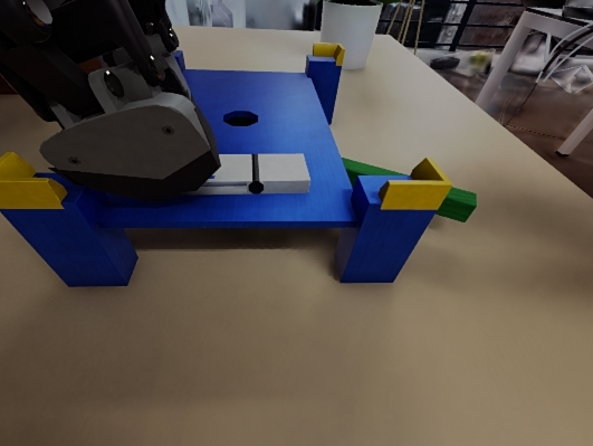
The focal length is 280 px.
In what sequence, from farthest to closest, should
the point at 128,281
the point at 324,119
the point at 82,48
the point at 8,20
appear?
the point at 324,119 → the point at 128,281 → the point at 82,48 → the point at 8,20

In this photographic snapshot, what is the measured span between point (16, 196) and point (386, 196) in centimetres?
16.1

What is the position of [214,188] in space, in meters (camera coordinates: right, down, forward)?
(-0.045, -0.018, 0.151)

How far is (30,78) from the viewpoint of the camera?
0.07 m

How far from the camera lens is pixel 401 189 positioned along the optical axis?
12.9cm

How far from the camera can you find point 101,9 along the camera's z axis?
80mm

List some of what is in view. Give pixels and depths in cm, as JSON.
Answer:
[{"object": "blue stand", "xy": [305, 106], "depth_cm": 25.1}]

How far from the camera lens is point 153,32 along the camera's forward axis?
134 millimetres

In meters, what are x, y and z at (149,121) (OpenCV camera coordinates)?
(-0.051, -0.035, 0.094)

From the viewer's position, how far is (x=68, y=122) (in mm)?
89

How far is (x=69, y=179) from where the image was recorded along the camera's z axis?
11.1 cm

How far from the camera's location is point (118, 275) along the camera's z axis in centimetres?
15.2

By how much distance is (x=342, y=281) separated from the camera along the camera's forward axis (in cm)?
17.6

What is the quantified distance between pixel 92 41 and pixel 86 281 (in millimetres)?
129

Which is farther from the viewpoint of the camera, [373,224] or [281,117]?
[281,117]

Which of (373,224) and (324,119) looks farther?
(324,119)

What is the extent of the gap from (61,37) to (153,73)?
0.085 ft

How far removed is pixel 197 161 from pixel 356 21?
469 millimetres
